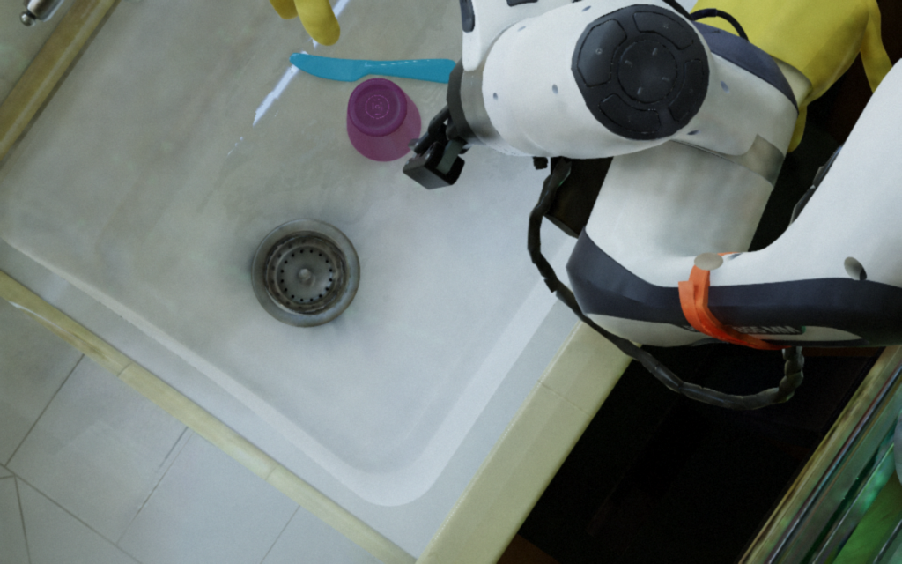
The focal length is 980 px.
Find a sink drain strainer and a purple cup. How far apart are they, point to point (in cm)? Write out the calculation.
Sink drain strainer: at (303, 275), depth ≈ 101.0 cm
Purple cup: at (390, 133), depth ≈ 93.2 cm
Offset in the image plane ≈ 16.4 cm
Depth offset = 101.0 - 93.2 = 7.8 cm
Straight-line distance = √(offset in the image plane² + depth offset²) = √(16.4² + 7.8²) = 18.2 cm
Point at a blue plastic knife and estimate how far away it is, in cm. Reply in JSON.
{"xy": [351, 71], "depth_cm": 101.4}
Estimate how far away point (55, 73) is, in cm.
85.0
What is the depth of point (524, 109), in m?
0.547
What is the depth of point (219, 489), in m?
0.810
